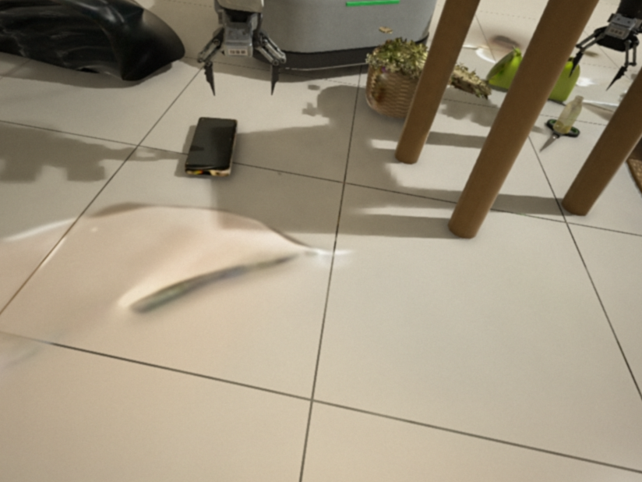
Question: What's the camera depth reading for the black rectangular slab at (x=205, y=156), in cm? Round it.
Answer: 80 cm

Question: Would you say the black plastic bag at (x=37, y=10) lies more than 40 cm from where the camera is? Yes or no?
Answer: Yes

Question: What's the distance to the spot at (x=273, y=82) from the camera position, in cm? Round it.
Answer: 70 cm

Question: When you look at this picture and think about how far things are from the camera, which would you say is nearer, the spot at (x=395, y=94) or the spot at (x=215, y=56)?
Answer: The spot at (x=215, y=56)

